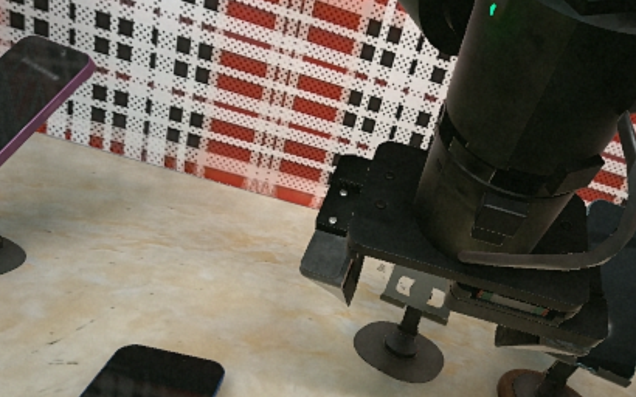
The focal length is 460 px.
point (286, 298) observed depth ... 0.45 m.
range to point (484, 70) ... 0.13 m.
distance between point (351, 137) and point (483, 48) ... 0.62 m.
